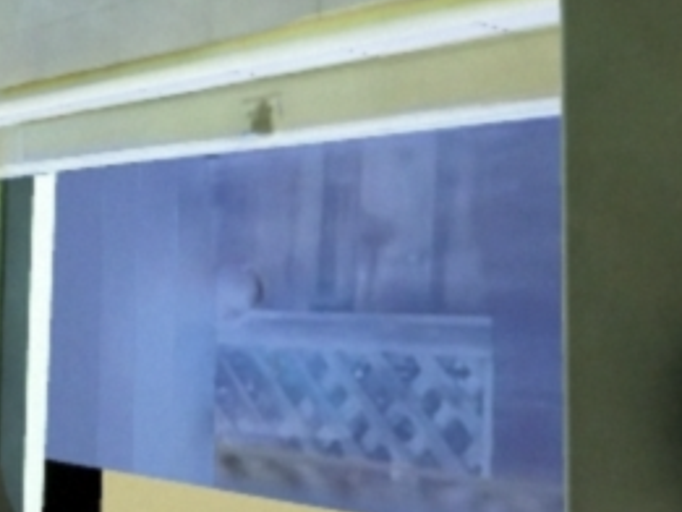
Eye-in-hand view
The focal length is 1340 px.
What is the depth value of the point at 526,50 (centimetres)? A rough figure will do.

87cm

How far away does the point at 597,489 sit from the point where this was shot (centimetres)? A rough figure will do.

18cm

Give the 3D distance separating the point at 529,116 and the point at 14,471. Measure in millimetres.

743mm

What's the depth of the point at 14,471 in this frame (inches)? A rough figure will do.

55in

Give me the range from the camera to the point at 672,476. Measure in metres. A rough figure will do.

0.18m

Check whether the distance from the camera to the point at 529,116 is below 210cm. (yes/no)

yes

